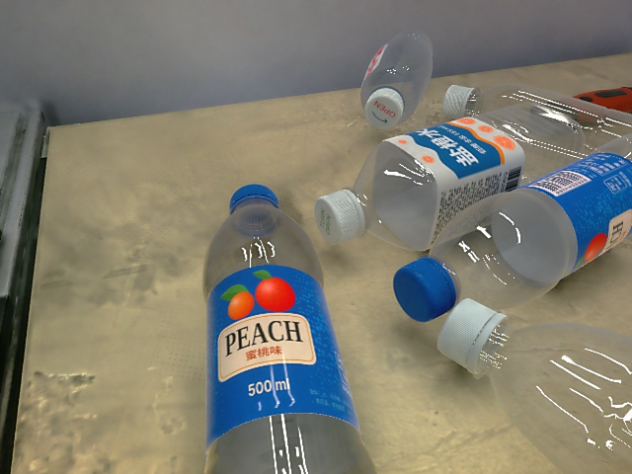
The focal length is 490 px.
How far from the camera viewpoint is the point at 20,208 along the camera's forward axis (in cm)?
34.8

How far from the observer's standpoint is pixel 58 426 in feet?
0.734

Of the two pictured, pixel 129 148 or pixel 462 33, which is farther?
pixel 462 33

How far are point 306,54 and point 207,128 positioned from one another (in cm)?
15.0

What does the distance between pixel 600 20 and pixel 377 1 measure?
0.318 meters

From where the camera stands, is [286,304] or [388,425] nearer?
[286,304]

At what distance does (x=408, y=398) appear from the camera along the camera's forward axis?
0.780 feet

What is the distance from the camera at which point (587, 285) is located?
0.300m

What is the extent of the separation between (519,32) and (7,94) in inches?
22.23

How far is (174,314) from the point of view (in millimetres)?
277

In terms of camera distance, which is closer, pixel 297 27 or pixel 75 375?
pixel 75 375

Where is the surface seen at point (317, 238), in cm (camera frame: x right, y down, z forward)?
(0.1, 0.1, 33.2)

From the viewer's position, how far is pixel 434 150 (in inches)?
11.81

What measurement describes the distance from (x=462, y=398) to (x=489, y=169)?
5.43 inches

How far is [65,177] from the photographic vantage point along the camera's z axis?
1.267 ft

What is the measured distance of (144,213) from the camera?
0.351m

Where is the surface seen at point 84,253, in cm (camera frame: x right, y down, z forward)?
(-14.9, 1.0, 31.6)
